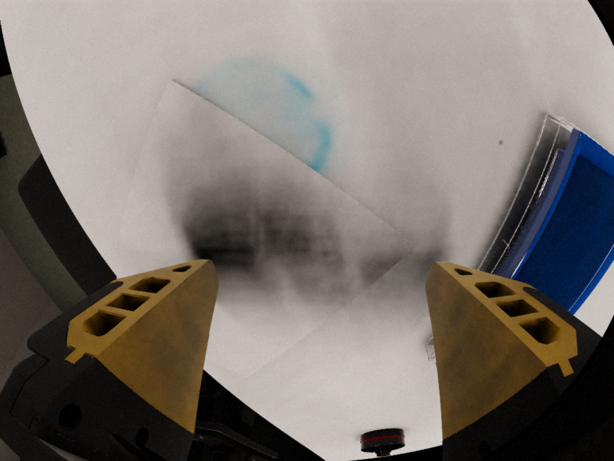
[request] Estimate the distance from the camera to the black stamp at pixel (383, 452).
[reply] approx. 22.5 cm
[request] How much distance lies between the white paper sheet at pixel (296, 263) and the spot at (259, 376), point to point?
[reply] approx. 11.0 cm
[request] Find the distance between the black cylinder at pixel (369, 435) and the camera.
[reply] approx. 23.8 cm
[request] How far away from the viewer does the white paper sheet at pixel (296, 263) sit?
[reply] approx. 10.8 cm
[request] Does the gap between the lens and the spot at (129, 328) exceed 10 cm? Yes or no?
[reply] no
